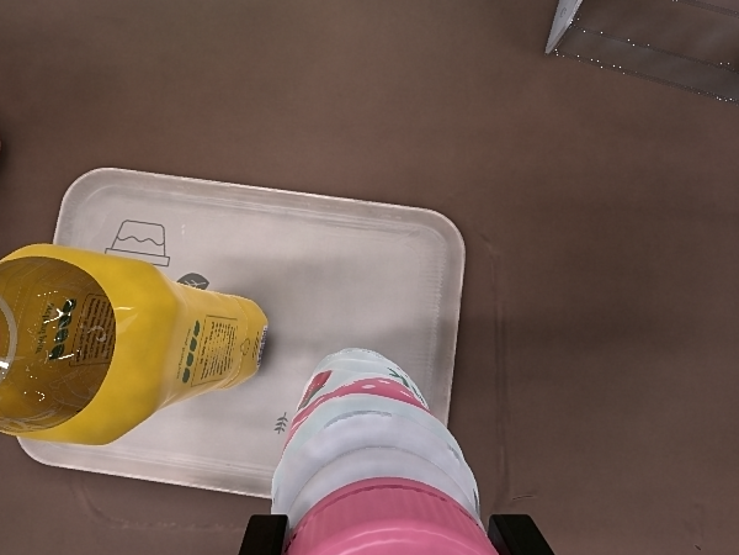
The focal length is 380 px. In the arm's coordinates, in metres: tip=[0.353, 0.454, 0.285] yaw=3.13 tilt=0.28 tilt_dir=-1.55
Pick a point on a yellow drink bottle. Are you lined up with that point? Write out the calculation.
Yellow drink bottle: at (78, 344)
Spot straight below the gripper: (358, 392)
Offset right in the picture ≈ -0.078 m
Offset up in the picture ≈ 0.039 m
Picture right, in the arm's axes = (cos(yaw), sin(yaw)) = (cos(3.13), sin(3.13)) = (-1.000, 0.012)
Picture up, in the arm's axes = (-sin(yaw), cos(yaw)) = (-0.012, -1.000)
Move = offset right × picture right + offset up × picture up = -0.078 × (-1.000, 0.012) + 0.039 × (-0.012, -1.000) = (0.078, -0.040) m
Goal = tip + move = (0.353, 0.454) + (0.078, -0.040) = (0.431, 0.414) m
Distance to move = √(0.078² + (-0.040)²) = 0.088 m
Lined up (within 0.02 m)? 0.088 ≥ 0.02, so no
